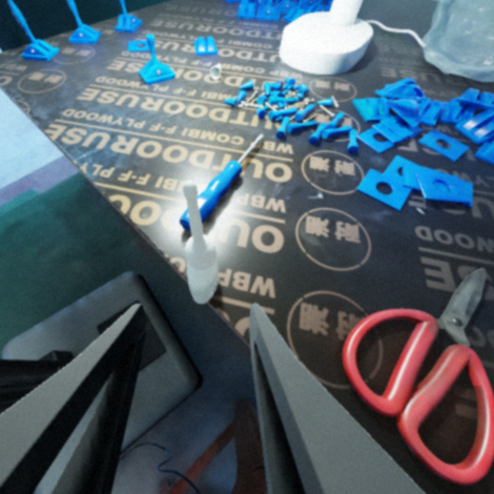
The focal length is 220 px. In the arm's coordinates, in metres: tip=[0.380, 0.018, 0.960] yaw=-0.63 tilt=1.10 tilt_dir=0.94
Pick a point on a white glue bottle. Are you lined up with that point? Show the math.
White glue bottle: at (208, 279)
Spot straight below the gripper: (214, 357)
Gap right in the picture ≈ 0.003 m
Gap up in the picture ≈ 0.025 m
Picture right, in the arm's axes = (cos(yaw), sin(yaw)) = (cos(-0.63), sin(-0.63)) = (0.808, -0.589)
Picture up, in the arm's axes = (-sin(yaw), cos(yaw)) = (0.589, 0.808)
Move = gap right × picture right + gap up × picture up = 0.003 × (0.808, -0.589) + 0.025 × (0.589, 0.808) = (0.017, 0.018) m
New position = tip + move = (0.380, 0.018) + (0.017, 0.018) = (0.397, 0.036) m
Distance to move = √(0.017² + 0.018²) = 0.025 m
Lined up (within 0.02 m)? 0.025 ≥ 0.02, so no
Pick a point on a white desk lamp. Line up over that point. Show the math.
White desk lamp: at (337, 40)
Spot straight below the gripper: (214, 357)
Gap right in the picture ≈ 0.182 m
Gap up in the picture ≈ 0.387 m
Picture right, in the arm's axes = (cos(yaw), sin(yaw)) = (cos(-0.63), sin(-0.63)) = (0.808, -0.589)
Picture up, in the arm's axes = (-sin(yaw), cos(yaw)) = (0.589, 0.808)
Move = gap right × picture right + gap up × picture up = 0.182 × (0.808, -0.589) + 0.387 × (0.589, 0.808) = (0.375, 0.205) m
New position = tip + move = (0.380, 0.018) + (0.375, 0.205) = (0.755, 0.223) m
Distance to move = √(0.375² + 0.205²) = 0.427 m
Lined up already (within 0.02 m)? 0.427 ≥ 0.02, so no
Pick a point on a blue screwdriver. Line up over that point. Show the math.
Blue screwdriver: at (211, 193)
Spot straight below the gripper: (214, 357)
Gap right in the picture ≈ 0.003 m
Gap up in the picture ≈ 0.109 m
Picture right, in the arm's axes = (cos(yaw), sin(yaw)) = (cos(-0.63), sin(-0.63)) = (0.808, -0.589)
Picture up, in the arm's axes = (-sin(yaw), cos(yaw)) = (0.589, 0.808)
Move = gap right × picture right + gap up × picture up = 0.003 × (0.808, -0.589) + 0.109 × (0.589, 0.808) = (0.067, 0.086) m
New position = tip + move = (0.380, 0.018) + (0.067, 0.086) = (0.447, 0.104) m
Distance to move = √(0.067² + 0.086²) = 0.109 m
Lined up already (within 0.02 m)? 0.109 ≥ 0.02, so no
